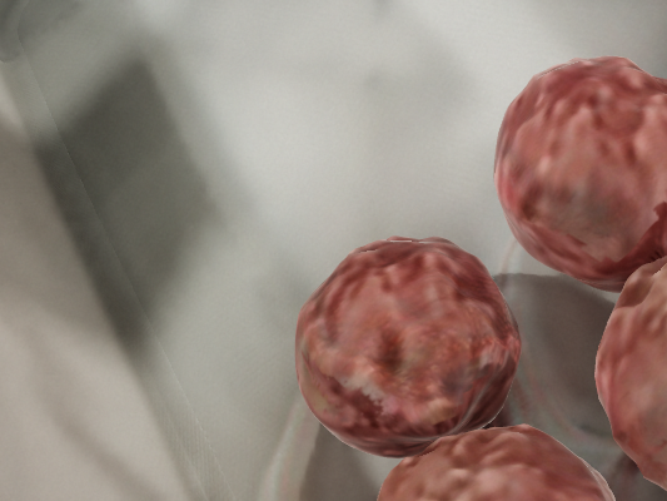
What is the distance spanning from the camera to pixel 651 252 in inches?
10.39

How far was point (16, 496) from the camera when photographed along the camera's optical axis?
287 millimetres

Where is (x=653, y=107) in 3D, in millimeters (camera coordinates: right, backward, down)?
(79, -258, -35)

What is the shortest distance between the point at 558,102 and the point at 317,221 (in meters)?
0.12

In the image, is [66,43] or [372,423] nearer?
[372,423]

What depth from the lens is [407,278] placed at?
0.914ft

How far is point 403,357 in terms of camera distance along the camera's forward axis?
0.27m

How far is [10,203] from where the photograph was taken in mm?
399

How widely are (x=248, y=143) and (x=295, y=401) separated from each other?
103 mm

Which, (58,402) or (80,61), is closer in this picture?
(58,402)

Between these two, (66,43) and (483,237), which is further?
(66,43)

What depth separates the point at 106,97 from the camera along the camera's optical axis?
1.435 feet

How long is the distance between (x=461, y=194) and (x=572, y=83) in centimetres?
8.0

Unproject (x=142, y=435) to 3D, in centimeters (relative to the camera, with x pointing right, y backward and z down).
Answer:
(-6.4, -35.2, 6.2)

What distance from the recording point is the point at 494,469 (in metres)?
0.24

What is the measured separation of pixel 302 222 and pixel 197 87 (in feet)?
0.27

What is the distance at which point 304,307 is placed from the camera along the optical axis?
0.966 ft
